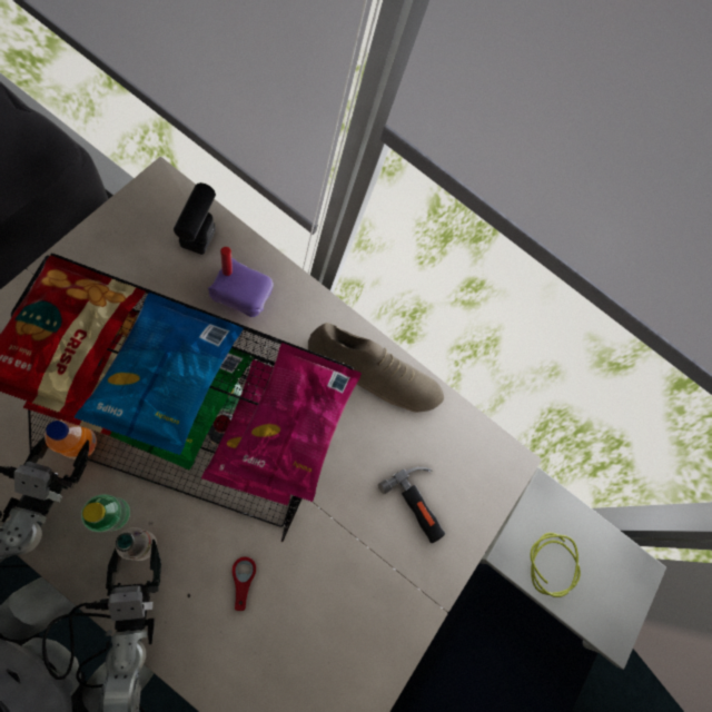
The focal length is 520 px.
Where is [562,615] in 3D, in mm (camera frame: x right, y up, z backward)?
(459, -577, -1150)

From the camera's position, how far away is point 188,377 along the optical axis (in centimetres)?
72.9

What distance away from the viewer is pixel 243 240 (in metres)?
1.248

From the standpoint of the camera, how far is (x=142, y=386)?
0.712 meters

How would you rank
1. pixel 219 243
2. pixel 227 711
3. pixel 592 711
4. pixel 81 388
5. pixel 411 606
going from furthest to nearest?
pixel 592 711 > pixel 219 243 > pixel 411 606 > pixel 227 711 > pixel 81 388

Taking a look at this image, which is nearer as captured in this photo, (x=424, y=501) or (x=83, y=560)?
(x=83, y=560)

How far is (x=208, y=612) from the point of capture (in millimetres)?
993

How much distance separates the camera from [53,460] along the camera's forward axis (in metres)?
1.019

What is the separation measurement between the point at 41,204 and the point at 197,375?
1032mm

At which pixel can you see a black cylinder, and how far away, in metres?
[197,224], 1.107 metres

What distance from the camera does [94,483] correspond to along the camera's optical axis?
102.1 centimetres

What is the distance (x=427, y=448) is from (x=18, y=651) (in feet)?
2.675

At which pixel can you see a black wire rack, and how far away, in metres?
[255, 333], 0.797 metres

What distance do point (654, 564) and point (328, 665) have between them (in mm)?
804

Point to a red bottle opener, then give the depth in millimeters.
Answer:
(245,582), 1015 millimeters

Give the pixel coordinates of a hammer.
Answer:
[427, 520]

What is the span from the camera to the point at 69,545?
3.215 ft

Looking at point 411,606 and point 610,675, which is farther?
point 610,675

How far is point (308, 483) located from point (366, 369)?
411mm

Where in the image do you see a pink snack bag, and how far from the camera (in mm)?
(300,409), 745 mm

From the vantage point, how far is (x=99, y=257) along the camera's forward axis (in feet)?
3.815

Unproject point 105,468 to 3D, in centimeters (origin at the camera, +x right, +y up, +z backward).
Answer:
(-50.1, -22.6, -103.3)

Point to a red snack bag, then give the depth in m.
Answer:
(32,345), 0.699 m
